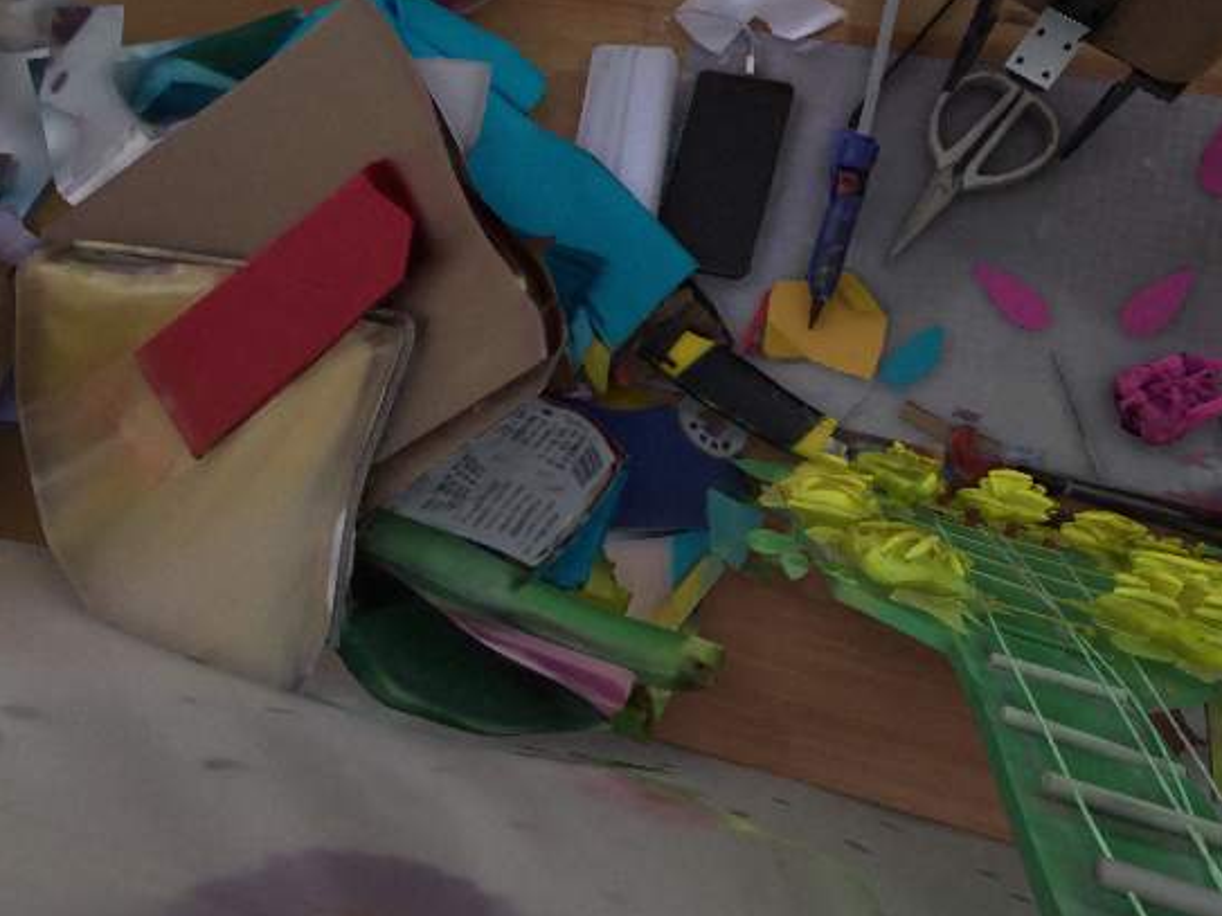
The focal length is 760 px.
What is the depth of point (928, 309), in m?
0.539
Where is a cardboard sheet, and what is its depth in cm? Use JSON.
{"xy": [525, 388], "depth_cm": 40.8}
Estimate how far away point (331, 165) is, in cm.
47.8
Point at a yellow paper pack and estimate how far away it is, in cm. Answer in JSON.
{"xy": [286, 478], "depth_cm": 43.1}
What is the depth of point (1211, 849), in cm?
20.2
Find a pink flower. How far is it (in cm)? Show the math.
Pixel: (1169, 403)
Opposite edges: (1168, 356), (1190, 431)
Apparent size = sqrt((1190 - 1168)**2 + (431 - 356)**2) = 78 px
Real size ~ 5.0 cm
Depth = focal length * real size / apparent size = 760 * 5.0 / 78 = 48.7 cm
